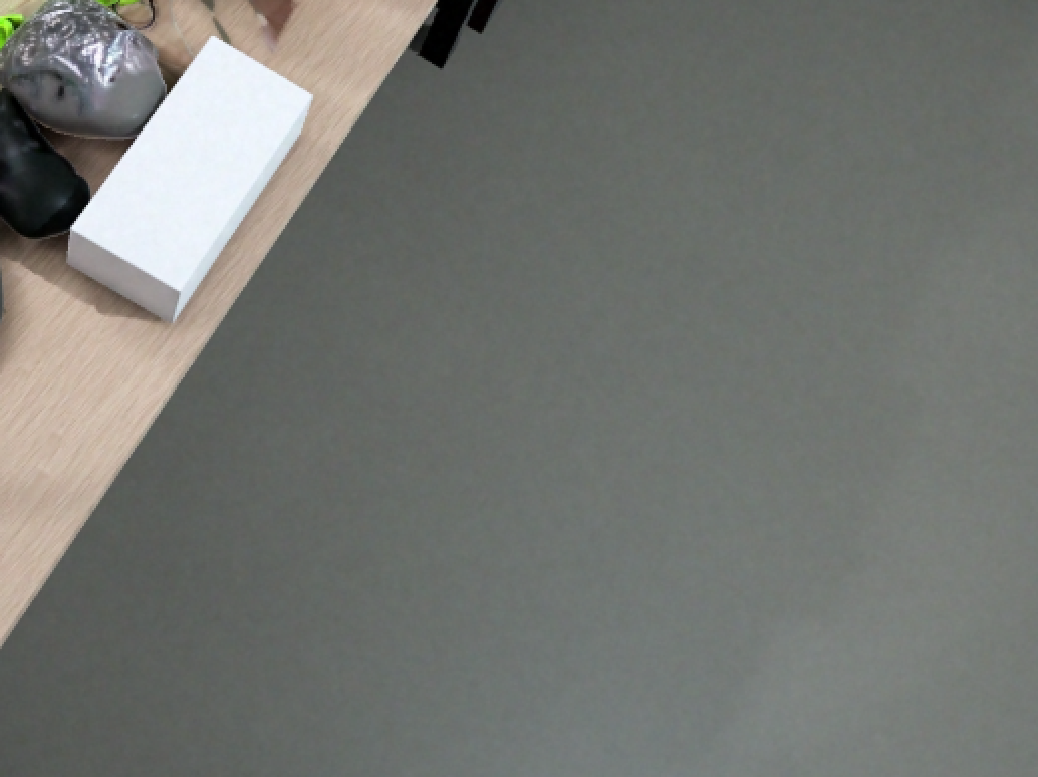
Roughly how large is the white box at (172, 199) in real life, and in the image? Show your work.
Physical size ≈ 23.1 cm
Opposite edges: (112, 289), (262, 66)
Size in pixels = √((262 - 112)² + (289 - 66)²) = 269 px
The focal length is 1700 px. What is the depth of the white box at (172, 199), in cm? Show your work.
Distance from the camera = focal length × physical size / size in pixels = 1700 × 23.1 / 269 = 146.0 cm
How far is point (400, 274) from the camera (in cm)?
233.4
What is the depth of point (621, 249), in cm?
245.8
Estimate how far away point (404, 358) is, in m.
2.290
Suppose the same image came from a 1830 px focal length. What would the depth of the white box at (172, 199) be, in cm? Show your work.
Distance from the camera = focal length × physical size / size in pixels = 1830 × 23.1 / 269 = 157.1 cm
